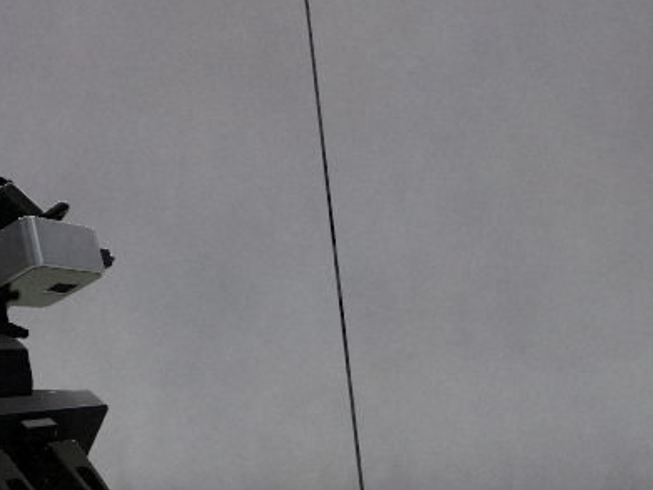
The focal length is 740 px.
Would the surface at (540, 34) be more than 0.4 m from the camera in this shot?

yes

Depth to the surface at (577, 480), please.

0.483 m

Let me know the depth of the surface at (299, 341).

0.576 m

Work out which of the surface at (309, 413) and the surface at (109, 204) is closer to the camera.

the surface at (309, 413)

